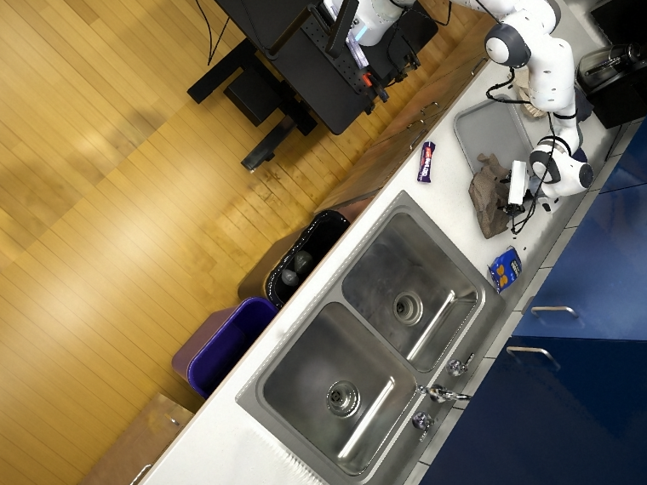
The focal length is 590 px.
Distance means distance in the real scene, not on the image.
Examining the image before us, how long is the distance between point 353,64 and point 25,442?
1.735 metres

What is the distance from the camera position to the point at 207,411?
1.551 metres

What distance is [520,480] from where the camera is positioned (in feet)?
3.195

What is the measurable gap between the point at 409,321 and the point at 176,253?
0.996 metres

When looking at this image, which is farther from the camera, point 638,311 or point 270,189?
point 270,189

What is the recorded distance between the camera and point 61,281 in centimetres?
220.9

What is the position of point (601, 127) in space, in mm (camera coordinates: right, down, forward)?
(1103, -458, 2348)

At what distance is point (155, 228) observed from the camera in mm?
2381

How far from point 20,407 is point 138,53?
144.0 cm

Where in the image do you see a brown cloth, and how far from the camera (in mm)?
(492, 196), 1965 mm

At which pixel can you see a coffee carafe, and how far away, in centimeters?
(591,70), 219.8 centimeters

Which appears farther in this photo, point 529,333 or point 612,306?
point 529,333

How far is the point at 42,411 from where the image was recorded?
2.133 meters

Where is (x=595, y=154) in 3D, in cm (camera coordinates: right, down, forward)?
(106.4, -34.5, 231.5)

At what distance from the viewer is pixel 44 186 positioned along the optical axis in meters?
2.221

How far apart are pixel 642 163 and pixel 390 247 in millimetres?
821

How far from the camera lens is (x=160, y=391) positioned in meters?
2.317

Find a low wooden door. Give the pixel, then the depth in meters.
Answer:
(357, 190), 2.291 meters

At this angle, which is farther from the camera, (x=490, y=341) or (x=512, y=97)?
(x=512, y=97)

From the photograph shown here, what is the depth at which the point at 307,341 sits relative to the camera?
1.830 metres
